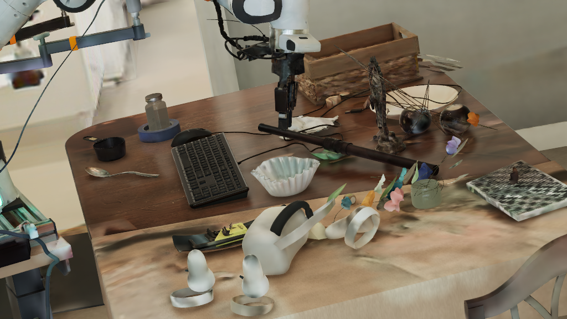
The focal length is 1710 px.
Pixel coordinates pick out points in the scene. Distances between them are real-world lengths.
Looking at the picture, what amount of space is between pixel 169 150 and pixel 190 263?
3.443ft

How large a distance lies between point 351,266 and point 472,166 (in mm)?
555

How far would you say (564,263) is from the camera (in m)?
2.846

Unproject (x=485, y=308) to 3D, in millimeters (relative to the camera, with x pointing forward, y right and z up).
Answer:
(2851, 337, -247)

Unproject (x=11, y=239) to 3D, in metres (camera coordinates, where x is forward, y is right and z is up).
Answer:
(3.708, -0.588, -0.173)

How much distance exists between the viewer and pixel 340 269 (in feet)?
11.086

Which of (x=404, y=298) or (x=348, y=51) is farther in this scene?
(x=348, y=51)

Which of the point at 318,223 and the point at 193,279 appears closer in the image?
the point at 193,279

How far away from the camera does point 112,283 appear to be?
11.542ft

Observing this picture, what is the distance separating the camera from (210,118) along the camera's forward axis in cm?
450.5

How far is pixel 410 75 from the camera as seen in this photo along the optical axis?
4.495 m

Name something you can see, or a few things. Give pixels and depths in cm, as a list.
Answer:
- long black rod (310,139): 405.2 cm
- chair (506,297): 285.1 cm
- white vr controller (197,272): 330.4 cm
- flat patterned slab (539,190): 355.4 cm
- blue tape roll (169,130): 439.1 cm
- white vr headset (273,243): 338.1 cm

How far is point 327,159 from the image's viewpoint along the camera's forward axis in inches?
157.75

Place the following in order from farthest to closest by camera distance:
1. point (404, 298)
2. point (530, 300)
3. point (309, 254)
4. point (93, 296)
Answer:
point (93, 296)
point (309, 254)
point (404, 298)
point (530, 300)

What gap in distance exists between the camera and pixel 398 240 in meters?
3.467

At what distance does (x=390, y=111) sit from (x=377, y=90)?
0.321 m

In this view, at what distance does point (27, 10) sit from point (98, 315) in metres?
1.788

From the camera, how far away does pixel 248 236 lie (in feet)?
11.172
